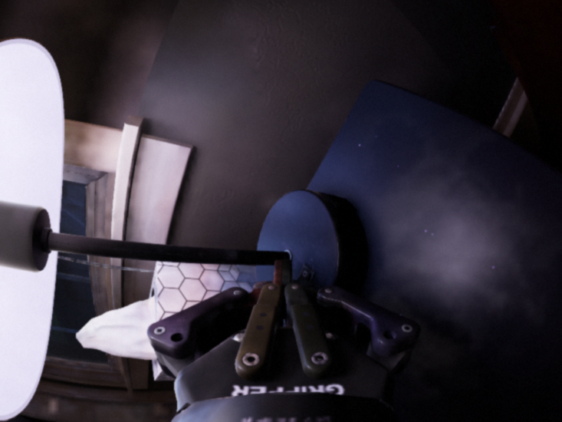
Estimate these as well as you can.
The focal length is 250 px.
Q: How far back from the lens is pixel (x=151, y=199)? In inches, please. No need to be exact.
A: 12 inches.
Q: I'm trying to figure out if pixel (x=31, y=254) or pixel (x=282, y=114) is closer to the camera. Which?
A: Pixel (x=31, y=254).
Q: distance from pixel (x=31, y=254) to pixel (x=274, y=84)? In inches, please. No need to be exact.
A: 11 inches.
Q: Pixel (x=389, y=291) — depth? In inches, please. No need to be exact.
A: 6 inches.
Q: Which is nearer in depth, pixel (x=274, y=84) or pixel (x=145, y=411)?
A: Pixel (x=274, y=84).
Q: Pixel (x=479, y=378) is how far from the camera? In inches, please. No need to be exact.
A: 3 inches.
